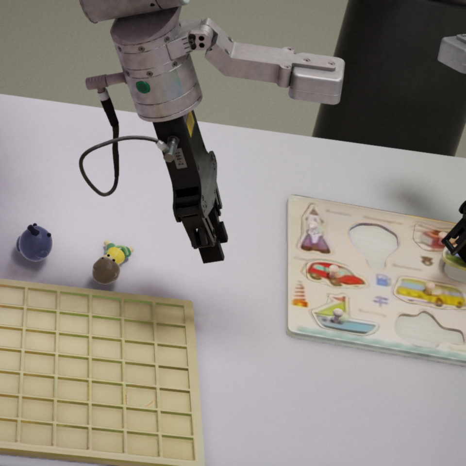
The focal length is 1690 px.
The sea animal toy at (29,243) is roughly 3 centimeters across.
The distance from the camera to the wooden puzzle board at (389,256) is 165 centimeters.
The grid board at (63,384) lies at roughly 142 centimeters from the camera.
